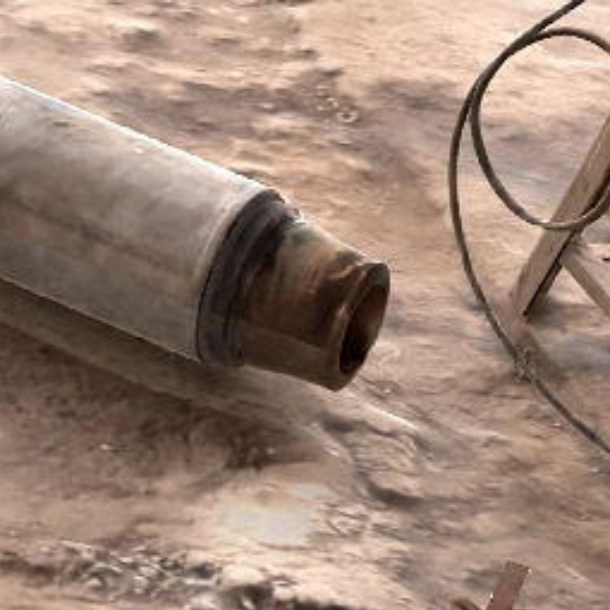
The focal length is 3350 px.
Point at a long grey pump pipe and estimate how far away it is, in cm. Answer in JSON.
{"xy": [245, 261], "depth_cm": 241.5}
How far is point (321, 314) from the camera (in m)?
2.414
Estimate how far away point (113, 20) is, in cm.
297.7
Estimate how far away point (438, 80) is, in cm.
302.0
